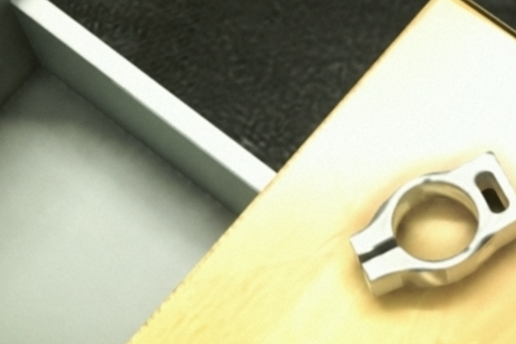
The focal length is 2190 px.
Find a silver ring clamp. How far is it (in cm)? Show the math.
Pixel: (494, 234)
Edge pixels: (360, 267), (513, 190)
Apparent span = √((513 − 360)² + (267 − 190)²) = 171 px
True span ≈ 5.1 cm
Depth = focal length × true span / apparent span = 2190 × 5.1 / 171 = 65.3 cm
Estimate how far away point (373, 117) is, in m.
0.677
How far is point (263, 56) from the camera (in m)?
1.669
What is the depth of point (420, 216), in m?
0.663
